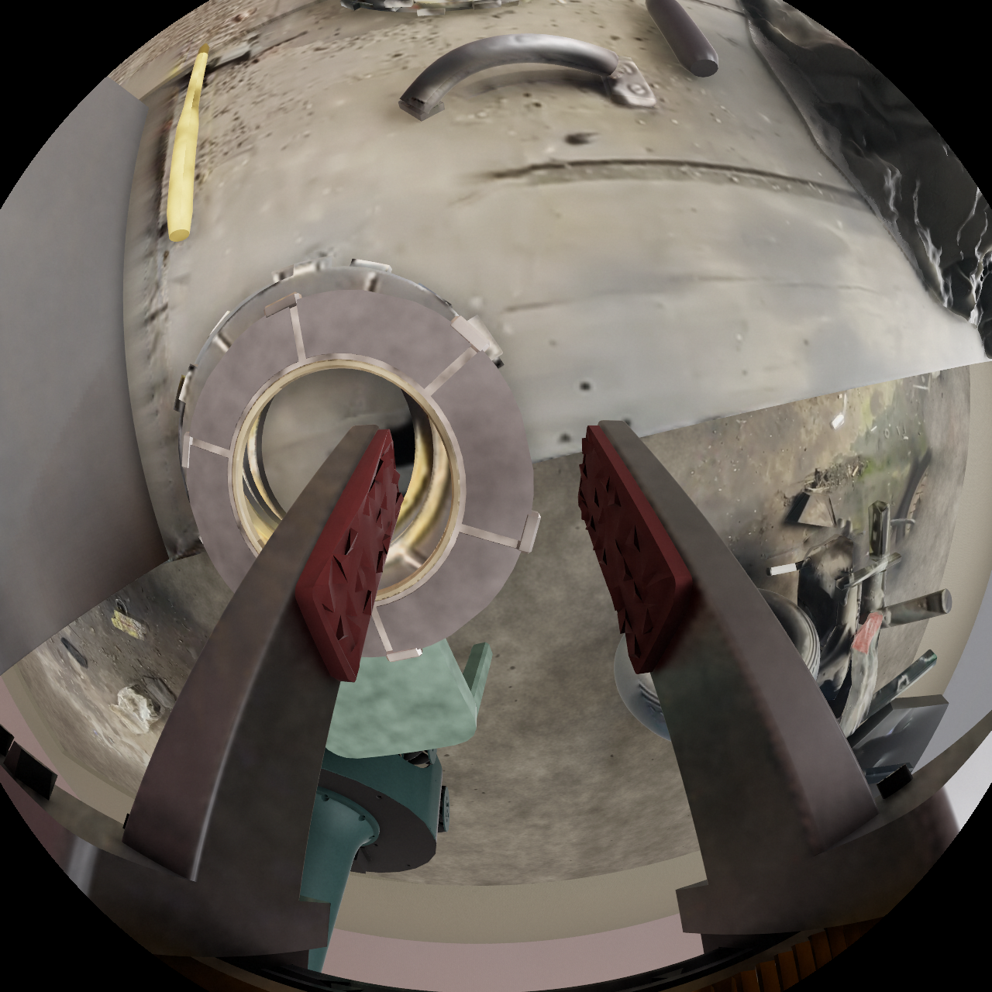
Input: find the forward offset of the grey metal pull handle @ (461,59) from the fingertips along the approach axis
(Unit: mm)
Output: 62 millimeters.
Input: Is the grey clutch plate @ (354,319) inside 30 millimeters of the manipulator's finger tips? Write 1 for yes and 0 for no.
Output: 0
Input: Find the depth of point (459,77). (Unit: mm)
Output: 72 millimeters.
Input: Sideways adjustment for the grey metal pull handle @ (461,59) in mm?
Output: Left by 7 millimeters.
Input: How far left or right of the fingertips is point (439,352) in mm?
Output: Left by 11 millimeters.
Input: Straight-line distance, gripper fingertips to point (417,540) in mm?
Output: 35 millimeters.
